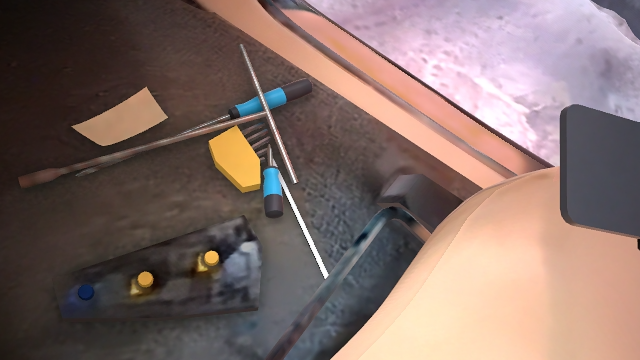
Question: how long is the beige curved sheet at [137, 115]
In cm, please. Roughly is fine. Digits only.
Answer: 9

